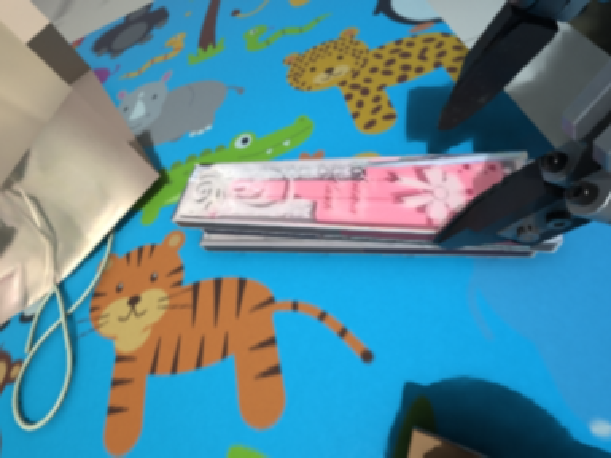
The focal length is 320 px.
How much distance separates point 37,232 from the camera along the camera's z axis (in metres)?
0.282

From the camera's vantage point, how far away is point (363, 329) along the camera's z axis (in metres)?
0.180

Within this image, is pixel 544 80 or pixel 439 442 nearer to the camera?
pixel 439 442

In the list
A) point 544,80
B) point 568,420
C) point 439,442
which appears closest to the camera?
point 439,442

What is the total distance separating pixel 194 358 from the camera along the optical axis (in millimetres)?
200

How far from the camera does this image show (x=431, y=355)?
16.5 cm

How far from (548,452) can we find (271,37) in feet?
1.359

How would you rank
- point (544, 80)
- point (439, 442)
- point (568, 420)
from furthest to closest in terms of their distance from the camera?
point (544, 80) → point (568, 420) → point (439, 442)

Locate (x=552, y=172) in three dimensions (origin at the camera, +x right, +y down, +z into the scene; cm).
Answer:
(6.2, -1.4, 8.4)

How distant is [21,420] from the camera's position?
0.685ft

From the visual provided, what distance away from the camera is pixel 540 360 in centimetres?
15.3

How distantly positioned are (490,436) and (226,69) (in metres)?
0.391

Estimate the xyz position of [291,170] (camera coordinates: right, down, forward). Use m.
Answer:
(-0.009, -0.037, 0.201)

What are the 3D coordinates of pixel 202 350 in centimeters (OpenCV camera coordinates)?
(-6.6, 7.8, 20.1)

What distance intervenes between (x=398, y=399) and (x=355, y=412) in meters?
0.022

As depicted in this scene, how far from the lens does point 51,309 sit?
25.6cm

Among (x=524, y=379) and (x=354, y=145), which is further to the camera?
(x=354, y=145)

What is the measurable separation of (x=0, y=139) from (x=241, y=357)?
259 millimetres

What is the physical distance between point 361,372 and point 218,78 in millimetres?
335

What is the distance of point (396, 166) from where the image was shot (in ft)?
0.592

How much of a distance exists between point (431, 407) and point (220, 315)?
13.2 cm

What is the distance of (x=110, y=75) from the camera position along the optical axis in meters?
0.448
